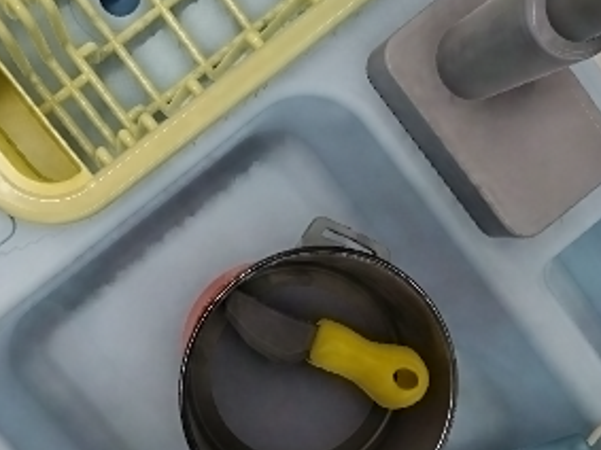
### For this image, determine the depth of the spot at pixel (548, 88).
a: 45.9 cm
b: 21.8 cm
b

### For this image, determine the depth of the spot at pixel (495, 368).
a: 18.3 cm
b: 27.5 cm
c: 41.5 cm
b

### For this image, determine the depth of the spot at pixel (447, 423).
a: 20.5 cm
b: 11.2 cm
a

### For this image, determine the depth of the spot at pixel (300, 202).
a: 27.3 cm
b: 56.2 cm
a

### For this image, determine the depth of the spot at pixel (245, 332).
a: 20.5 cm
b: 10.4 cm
a

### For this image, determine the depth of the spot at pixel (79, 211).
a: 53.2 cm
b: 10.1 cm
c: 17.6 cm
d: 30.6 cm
c

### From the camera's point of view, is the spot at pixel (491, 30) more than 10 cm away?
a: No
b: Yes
b

